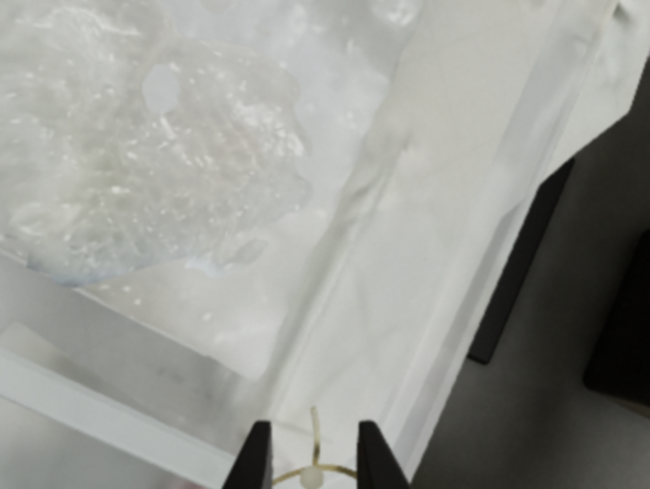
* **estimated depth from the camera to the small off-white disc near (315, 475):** 12.7 cm
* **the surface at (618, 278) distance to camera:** 60.2 cm
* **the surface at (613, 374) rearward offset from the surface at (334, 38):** 27.6 cm
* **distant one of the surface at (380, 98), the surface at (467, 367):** the surface at (467, 367)
